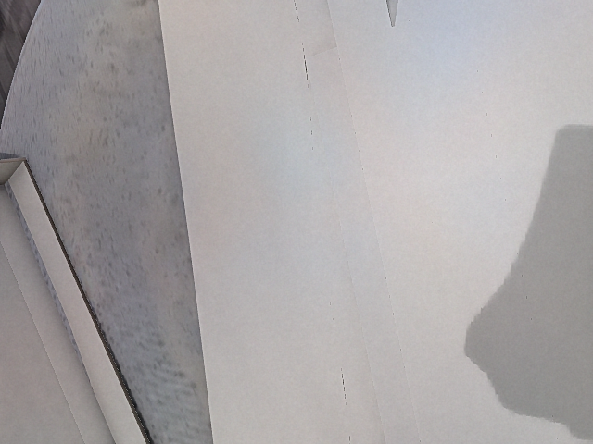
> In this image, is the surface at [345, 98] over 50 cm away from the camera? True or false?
False
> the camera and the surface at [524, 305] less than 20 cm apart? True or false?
False
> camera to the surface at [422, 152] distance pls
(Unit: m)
0.291 m
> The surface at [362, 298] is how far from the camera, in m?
0.309 m
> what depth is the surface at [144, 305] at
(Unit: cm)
38.2 cm
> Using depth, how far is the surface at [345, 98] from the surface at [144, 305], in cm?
16.1 cm
